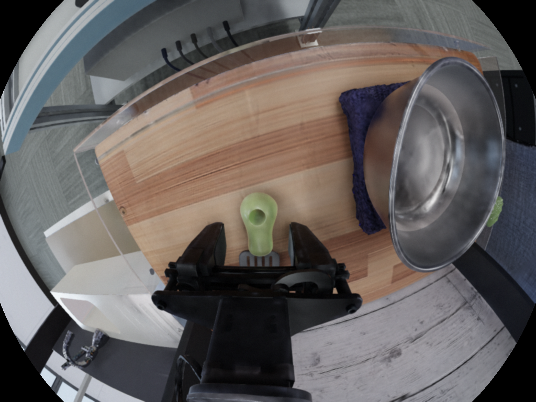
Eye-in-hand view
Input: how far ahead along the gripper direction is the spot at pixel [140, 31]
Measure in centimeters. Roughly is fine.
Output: Still 19 centimeters.
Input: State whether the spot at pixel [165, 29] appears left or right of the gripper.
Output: Easy: left.
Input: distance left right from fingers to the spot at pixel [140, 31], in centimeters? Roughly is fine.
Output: Probably 23 centimeters to the left.
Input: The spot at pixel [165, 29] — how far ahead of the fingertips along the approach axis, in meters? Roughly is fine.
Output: 0.23 meters more.
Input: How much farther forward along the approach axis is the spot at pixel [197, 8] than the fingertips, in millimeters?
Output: It's 210 millimeters.
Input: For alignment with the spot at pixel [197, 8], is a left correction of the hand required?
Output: yes
